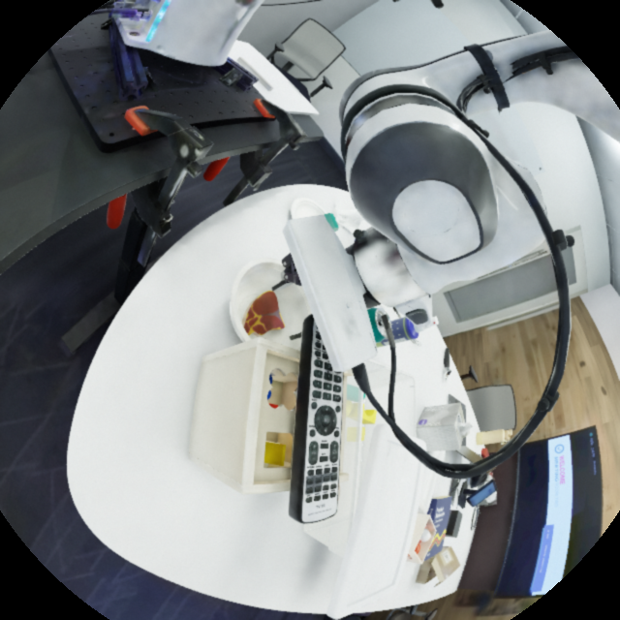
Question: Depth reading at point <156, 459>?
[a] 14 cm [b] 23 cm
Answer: b

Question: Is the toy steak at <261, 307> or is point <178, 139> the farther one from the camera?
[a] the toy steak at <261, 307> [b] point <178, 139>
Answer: a

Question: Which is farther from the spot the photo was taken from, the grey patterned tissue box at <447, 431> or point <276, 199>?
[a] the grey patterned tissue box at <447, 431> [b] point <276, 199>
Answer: a

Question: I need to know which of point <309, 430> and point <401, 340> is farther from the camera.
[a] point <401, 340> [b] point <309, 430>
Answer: a

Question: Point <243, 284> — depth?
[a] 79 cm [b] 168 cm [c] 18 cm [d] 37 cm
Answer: d

